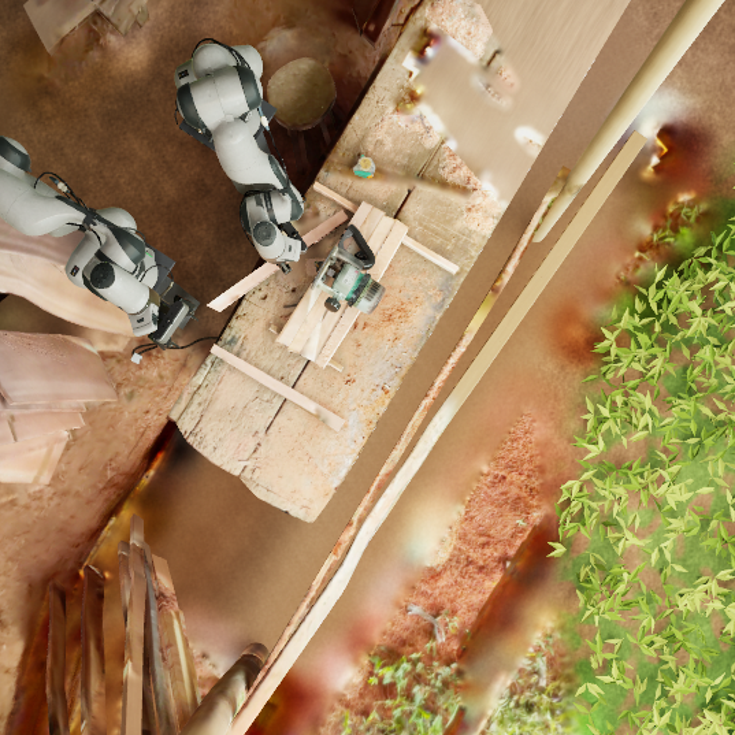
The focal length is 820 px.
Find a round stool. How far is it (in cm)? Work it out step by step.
Location: (305, 91)
Opposite edges: (282, 124), (335, 101)
Size in pixels = sqrt((335 - 282)**2 + (124 - 101)**2) = 58 px
Actual size ~ 20.7 cm
Depth = focal length * actual size / size in pixels = 820 * 20.7 / 58 = 292.7 cm
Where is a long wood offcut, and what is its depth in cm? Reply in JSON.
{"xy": [255, 277], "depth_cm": 270.1}
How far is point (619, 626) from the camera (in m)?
3.310
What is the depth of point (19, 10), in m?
3.454
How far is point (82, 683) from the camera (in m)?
2.795
